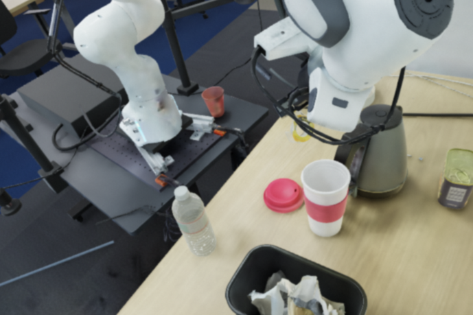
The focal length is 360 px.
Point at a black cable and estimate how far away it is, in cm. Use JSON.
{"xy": [433, 114], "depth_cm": 94.8}
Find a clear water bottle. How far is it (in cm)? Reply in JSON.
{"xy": [191, 214], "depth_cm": 69.1}
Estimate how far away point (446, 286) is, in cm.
64.9
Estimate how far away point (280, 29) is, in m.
0.50
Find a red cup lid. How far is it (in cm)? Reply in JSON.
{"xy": [285, 200], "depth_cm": 82.4}
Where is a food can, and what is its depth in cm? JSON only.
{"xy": [457, 184], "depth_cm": 70.4}
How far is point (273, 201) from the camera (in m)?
0.83
